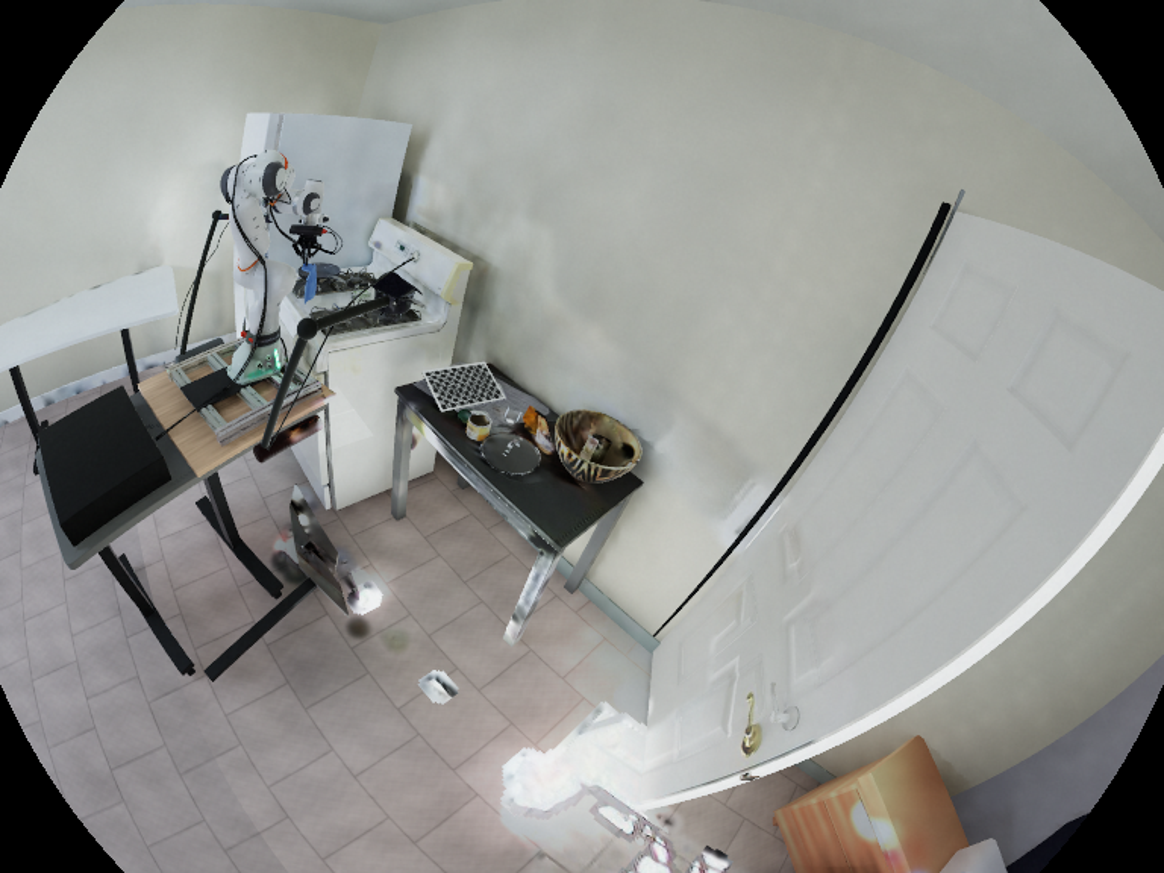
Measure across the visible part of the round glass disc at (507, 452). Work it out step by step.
Real size: about 21.0 cm
Opposite edges: (483, 440), (537, 467)
Apparent size = sqrt((537 - 483)^2 + (467 - 440)^2) = 60 px
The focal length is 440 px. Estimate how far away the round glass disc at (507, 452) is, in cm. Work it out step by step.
Depth = focal length * real size / apparent size = 440 * 21.0 / 60 = 154.0 cm
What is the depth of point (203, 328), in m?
2.221
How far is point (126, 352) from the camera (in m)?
1.472
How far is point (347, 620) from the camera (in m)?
1.480
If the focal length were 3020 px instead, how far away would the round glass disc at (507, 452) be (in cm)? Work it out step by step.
Depth = focal length * real size / apparent size = 3020 * 21.0 / 60 = 1057.0 cm
